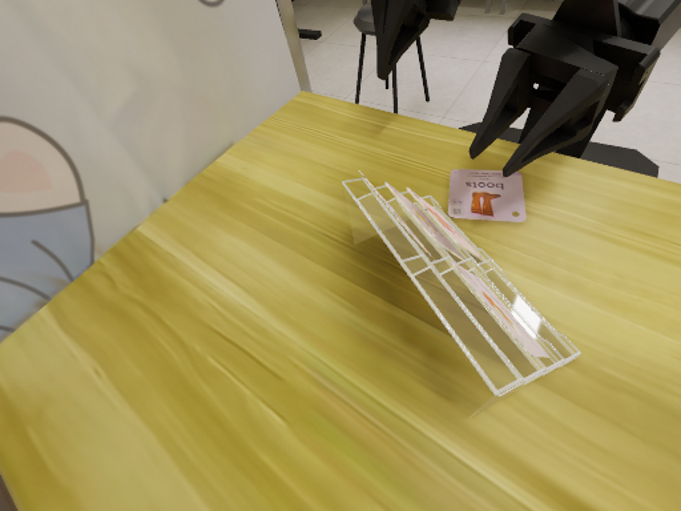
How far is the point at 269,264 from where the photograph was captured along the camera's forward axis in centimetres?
36.0

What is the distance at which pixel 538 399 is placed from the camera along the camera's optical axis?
0.246 m

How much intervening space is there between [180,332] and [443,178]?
344 millimetres

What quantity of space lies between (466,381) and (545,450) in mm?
66

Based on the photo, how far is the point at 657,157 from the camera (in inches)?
51.18

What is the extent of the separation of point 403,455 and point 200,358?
0.201 meters

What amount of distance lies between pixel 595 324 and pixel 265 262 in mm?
317

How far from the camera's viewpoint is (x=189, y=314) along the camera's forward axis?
0.338 m

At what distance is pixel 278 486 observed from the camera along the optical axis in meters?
0.240

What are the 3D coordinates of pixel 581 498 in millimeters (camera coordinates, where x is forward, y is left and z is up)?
(211, -159, -160)

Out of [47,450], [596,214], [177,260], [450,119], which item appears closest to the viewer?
[47,450]

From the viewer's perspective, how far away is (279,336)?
0.309 metres

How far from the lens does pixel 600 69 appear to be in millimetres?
216

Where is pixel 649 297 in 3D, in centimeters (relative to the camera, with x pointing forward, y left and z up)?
(27.7, -26.7, -3.6)

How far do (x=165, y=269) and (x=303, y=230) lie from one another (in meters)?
0.170

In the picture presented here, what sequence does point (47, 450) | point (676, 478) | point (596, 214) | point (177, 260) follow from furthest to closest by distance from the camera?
point (177, 260) → point (596, 214) → point (47, 450) → point (676, 478)

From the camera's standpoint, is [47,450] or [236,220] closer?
[47,450]

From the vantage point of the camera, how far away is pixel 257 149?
48.7 cm

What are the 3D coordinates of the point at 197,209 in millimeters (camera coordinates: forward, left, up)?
(431, 192, 62)

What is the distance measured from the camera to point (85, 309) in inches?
14.30

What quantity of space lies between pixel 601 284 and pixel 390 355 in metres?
0.202

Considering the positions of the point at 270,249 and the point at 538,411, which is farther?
the point at 270,249
